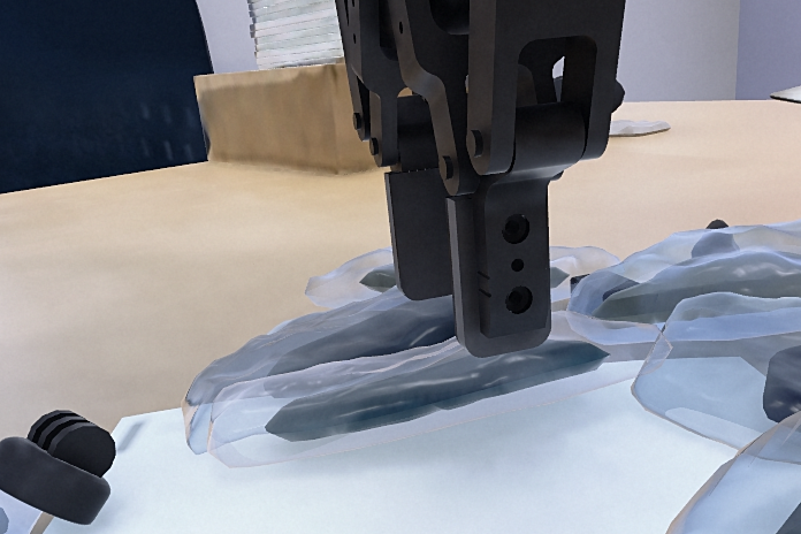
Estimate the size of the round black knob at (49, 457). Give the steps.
Real size ≈ 2.5 cm
Opposite edges: (12, 436), (110, 492)
Size in pixels = sqrt((110 - 12)^2 + (492 - 436)^2) = 113 px
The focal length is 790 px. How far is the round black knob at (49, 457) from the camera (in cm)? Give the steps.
Depth = focal length * real size / size in pixels = 790 * 2.5 / 113 = 17.5 cm
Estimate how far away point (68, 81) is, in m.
1.336
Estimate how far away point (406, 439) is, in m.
0.215
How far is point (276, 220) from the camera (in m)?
0.567
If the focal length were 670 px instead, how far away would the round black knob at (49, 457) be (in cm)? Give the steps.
Depth = focal length * real size / size in pixels = 670 * 2.5 / 113 = 14.8 cm
